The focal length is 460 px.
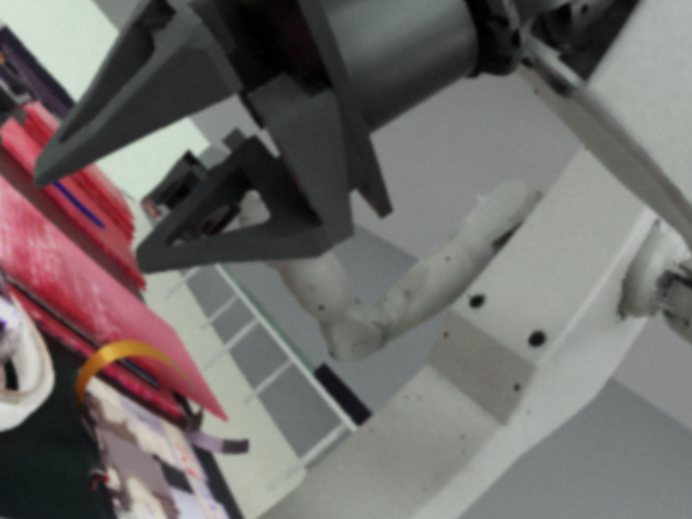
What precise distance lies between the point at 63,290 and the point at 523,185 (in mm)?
852

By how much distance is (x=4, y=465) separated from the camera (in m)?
0.132

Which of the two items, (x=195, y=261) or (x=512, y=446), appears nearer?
(x=195, y=261)

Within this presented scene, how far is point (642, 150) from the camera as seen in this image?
15.6 centimetres

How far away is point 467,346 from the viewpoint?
0.666 meters

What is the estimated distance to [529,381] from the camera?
57.7 cm

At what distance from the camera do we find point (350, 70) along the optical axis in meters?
0.134

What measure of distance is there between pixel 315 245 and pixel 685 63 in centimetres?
17.2

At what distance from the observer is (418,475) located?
60.3 centimetres

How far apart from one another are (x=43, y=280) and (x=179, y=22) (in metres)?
0.250

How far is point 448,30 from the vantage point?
13.9cm

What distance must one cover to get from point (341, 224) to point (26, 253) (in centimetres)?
24.5

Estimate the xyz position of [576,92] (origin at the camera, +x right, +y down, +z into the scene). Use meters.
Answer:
(0.097, -0.064, 0.163)

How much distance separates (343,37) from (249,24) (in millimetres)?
51

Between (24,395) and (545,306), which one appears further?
(545,306)

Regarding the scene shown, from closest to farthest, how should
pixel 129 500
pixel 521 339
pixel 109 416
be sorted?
pixel 129 500 < pixel 109 416 < pixel 521 339

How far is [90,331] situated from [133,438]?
0.097 metres

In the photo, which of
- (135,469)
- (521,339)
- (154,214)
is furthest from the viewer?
(521,339)

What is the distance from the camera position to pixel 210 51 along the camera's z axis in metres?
0.097

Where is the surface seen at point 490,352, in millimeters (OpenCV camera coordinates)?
(211, 133, 632)

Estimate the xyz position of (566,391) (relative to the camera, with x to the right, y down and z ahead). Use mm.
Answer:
(374, 218, 688)

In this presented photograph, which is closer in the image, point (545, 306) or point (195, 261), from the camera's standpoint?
point (195, 261)

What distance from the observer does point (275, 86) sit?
13.2cm
